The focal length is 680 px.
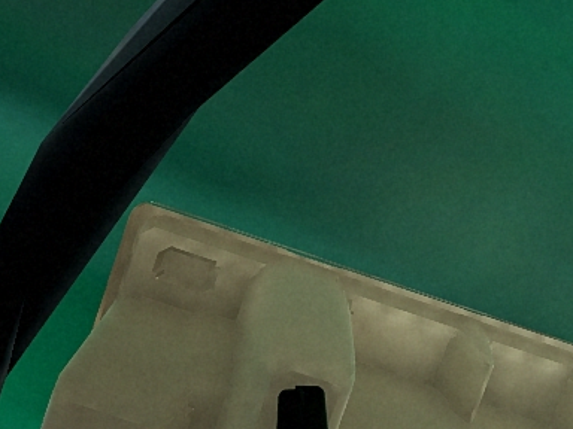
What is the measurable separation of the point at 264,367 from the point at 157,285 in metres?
0.096

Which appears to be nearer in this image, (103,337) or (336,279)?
(103,337)

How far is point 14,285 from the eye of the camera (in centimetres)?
4.2

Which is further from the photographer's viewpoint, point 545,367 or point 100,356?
point 545,367

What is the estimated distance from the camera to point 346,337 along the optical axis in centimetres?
18.5

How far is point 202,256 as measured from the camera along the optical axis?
0.804 ft

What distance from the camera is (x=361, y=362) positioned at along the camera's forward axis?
24.8 cm

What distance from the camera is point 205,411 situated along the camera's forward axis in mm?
187

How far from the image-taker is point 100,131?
3.4cm

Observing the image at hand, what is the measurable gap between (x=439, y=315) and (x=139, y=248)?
0.376 ft

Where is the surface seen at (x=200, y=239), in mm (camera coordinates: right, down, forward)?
(-31, 9, 249)

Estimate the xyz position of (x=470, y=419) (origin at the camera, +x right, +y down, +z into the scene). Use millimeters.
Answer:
(61, 68, 225)

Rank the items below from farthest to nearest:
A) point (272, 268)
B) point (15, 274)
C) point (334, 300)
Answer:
point (272, 268)
point (334, 300)
point (15, 274)

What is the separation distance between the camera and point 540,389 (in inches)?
9.78

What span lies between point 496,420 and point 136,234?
14.8 cm

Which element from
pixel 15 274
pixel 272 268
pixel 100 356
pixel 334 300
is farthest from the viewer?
pixel 272 268

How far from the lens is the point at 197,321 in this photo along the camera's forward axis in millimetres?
237

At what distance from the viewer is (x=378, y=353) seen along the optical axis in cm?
24.7

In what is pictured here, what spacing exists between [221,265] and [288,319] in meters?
0.069

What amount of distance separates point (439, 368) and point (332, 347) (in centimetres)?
9.2

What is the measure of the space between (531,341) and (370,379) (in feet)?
0.231

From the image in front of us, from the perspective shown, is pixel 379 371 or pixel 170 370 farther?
pixel 379 371

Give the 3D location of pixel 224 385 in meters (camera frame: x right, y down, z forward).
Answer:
(-0.018, 0.049, 0.195)
